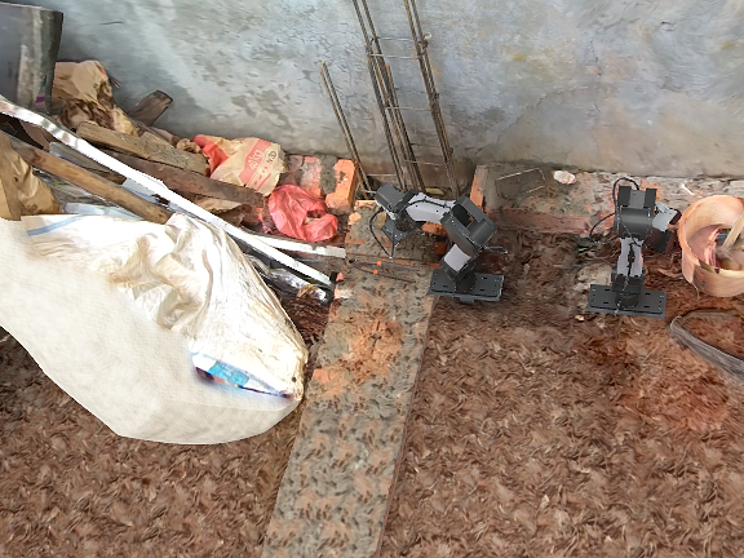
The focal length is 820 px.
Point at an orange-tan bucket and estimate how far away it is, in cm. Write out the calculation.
Position in the image: (740, 266)
Endpoints: (732, 196), (732, 295)
Span in the image = 295 - 196 = 99 px
Actual span ≈ 27.5 cm
Depth = focal length * actual span / span in the image = 820 * 27.5 / 99 = 227.8 cm
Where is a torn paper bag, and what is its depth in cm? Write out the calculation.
Position in the image: (226, 167)
Endpoints: (199, 146), (280, 173)
Span in the image = sqrt((280 - 199)^2 + (173 - 146)^2) = 85 px
Actual span ≈ 28.3 cm
Depth = focal length * actual span / span in the image = 820 * 28.3 / 85 = 273.0 cm
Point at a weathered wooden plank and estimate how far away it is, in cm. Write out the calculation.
Position in the image: (114, 138)
Endpoints: (76, 129), (205, 166)
Span in the image = sqrt((205 - 76)^2 + (166 - 129)^2) = 134 px
Actual span ≈ 38.6 cm
Depth = focal length * actual span / span in the image = 820 * 38.6 / 134 = 236.2 cm
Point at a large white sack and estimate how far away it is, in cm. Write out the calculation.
Position in the image: (198, 314)
Endpoints: (37, 215), (273, 425)
Span in the image = sqrt((273 - 37)^2 + (425 - 215)^2) = 316 px
Actual span ≈ 81.8 cm
Depth = focal length * actual span / span in the image = 820 * 81.8 / 316 = 212.3 cm
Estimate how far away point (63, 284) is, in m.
1.99
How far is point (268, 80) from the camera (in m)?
2.44
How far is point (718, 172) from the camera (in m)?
2.41
